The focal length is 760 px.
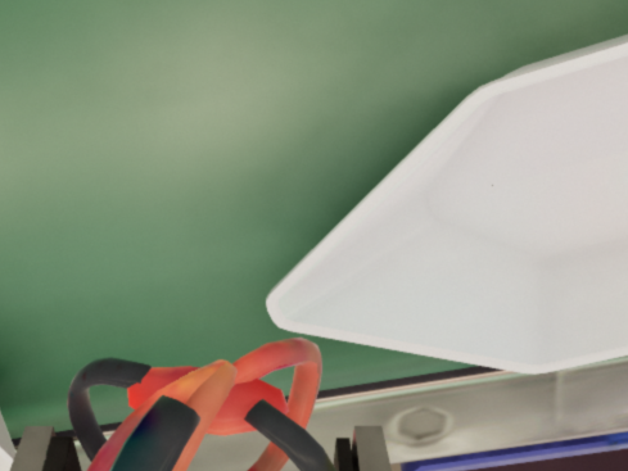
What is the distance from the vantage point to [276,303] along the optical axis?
0.559 feet

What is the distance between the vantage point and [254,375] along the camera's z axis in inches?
4.10

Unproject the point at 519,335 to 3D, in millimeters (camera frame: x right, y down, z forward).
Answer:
(50, 25, 189)

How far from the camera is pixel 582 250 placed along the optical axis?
0.196m

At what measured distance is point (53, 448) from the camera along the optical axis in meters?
0.106

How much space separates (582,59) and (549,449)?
86.6cm

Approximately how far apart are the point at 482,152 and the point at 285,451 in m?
0.101

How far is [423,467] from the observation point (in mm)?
932

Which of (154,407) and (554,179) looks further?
(554,179)

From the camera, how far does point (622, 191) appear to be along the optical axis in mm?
185

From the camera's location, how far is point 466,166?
0.585ft

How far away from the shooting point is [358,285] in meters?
0.180

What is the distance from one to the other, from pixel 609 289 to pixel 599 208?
0.020m

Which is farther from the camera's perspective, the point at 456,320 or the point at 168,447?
the point at 456,320

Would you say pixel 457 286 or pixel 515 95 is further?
pixel 457 286

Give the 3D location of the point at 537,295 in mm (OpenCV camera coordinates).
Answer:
(56, 15, 194)

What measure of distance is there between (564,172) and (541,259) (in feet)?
0.086
